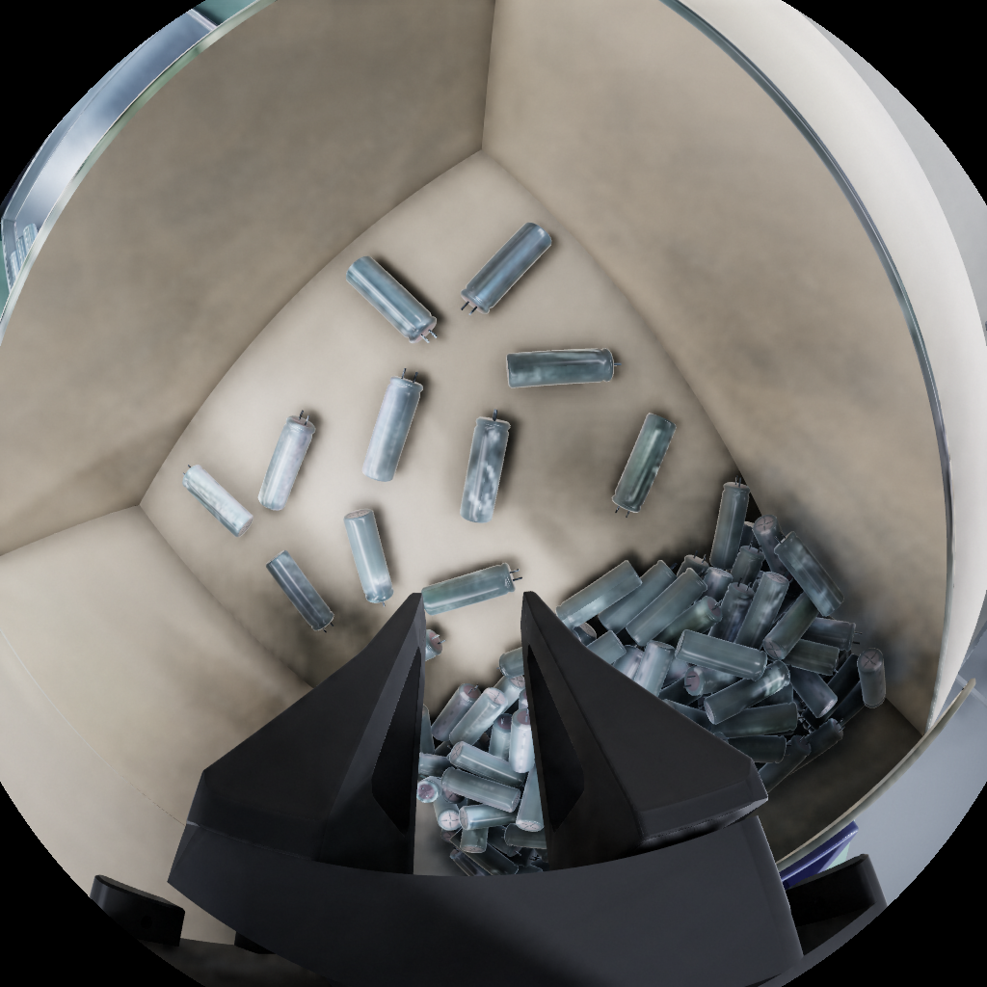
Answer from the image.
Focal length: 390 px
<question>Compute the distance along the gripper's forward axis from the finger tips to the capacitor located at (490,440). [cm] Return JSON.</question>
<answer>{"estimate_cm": 6}</answer>
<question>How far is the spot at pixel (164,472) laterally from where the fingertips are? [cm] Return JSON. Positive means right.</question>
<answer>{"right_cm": -17}</answer>
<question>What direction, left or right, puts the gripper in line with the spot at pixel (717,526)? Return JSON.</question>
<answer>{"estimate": "right"}</answer>
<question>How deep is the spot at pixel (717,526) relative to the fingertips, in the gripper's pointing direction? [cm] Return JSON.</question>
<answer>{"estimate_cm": 5}</answer>
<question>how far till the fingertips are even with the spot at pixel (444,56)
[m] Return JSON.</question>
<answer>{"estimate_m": 0.03}</answer>
